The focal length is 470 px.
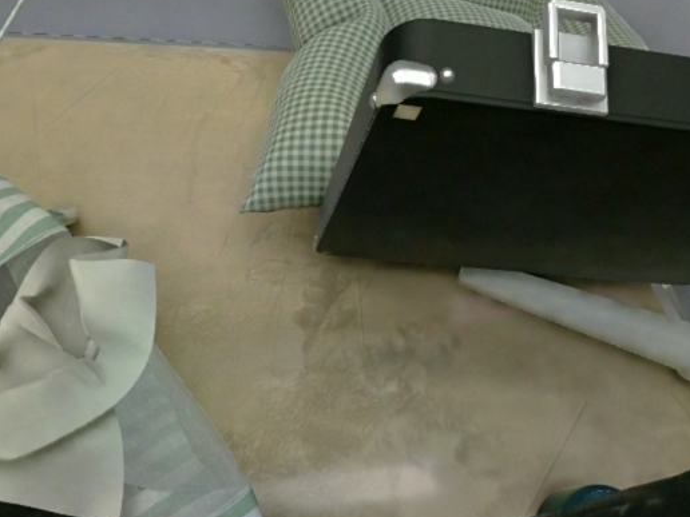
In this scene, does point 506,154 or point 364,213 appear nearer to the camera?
point 506,154

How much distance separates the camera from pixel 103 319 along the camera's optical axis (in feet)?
0.768

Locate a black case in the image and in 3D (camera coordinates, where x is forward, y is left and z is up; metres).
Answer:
(496,173), at (0.191, -0.060, 0.034)

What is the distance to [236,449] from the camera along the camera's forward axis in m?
0.284

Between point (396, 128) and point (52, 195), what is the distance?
325mm

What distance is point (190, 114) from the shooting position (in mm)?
448

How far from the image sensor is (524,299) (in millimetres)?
356

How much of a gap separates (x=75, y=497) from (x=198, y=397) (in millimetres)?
94

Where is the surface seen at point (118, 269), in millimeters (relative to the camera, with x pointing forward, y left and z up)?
(243, 117, -6)

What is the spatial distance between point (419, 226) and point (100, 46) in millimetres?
413

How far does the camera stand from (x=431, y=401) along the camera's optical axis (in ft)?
1.050

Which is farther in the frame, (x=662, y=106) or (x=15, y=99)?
(x=15, y=99)

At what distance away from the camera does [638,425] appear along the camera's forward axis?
0.332 metres

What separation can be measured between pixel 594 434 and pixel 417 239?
0.617 feet

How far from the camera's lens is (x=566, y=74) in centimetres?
14.4

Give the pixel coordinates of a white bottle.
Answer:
[599,317]

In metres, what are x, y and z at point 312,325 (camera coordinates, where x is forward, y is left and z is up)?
(0.340, 0.024, -0.049)

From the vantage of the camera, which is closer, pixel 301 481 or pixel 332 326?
pixel 301 481

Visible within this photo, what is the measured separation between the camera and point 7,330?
0.233m
